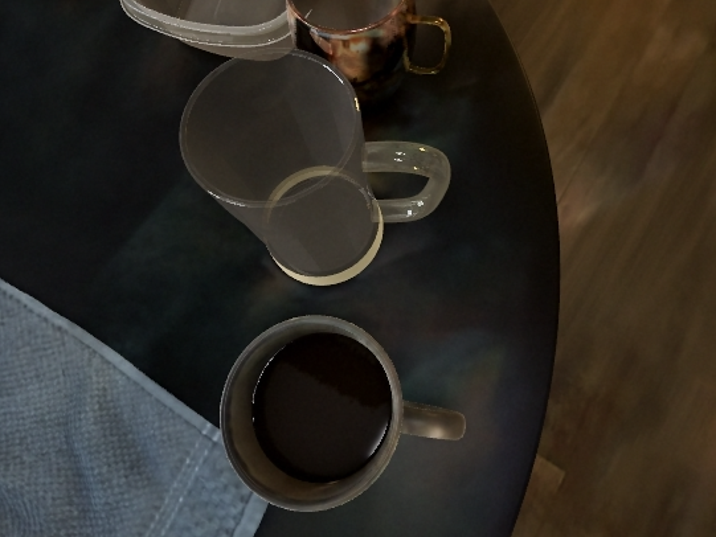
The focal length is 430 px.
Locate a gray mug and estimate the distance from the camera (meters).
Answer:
[316,413], 0.239 meters

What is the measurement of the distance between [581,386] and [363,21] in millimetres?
942

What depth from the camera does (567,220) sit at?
1081 mm

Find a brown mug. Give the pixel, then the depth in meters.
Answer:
(381, 8), 0.350 meters

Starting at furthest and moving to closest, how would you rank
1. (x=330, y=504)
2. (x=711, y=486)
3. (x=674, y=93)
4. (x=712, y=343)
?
(x=674, y=93) > (x=712, y=343) > (x=711, y=486) > (x=330, y=504)

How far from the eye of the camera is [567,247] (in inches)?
41.89

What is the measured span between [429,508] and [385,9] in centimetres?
38.0

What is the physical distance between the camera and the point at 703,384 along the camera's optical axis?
95.8 cm

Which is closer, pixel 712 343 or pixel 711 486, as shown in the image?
pixel 711 486

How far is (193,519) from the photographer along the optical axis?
0.302 m

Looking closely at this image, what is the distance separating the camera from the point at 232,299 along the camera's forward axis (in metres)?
0.340

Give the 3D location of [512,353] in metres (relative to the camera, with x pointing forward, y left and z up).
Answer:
(0.308, -0.112, -0.061)

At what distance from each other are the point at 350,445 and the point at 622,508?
3.247 ft

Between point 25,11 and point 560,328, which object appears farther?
point 560,328

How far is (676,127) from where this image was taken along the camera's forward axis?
1.112 m

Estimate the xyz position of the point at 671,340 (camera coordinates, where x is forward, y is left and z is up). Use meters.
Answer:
(0.987, -0.745, -0.170)

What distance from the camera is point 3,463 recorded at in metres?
0.321

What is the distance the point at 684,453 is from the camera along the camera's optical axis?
93.0cm

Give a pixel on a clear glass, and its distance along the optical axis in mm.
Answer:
(320, 195), 196 mm

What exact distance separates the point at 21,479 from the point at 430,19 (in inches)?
16.68
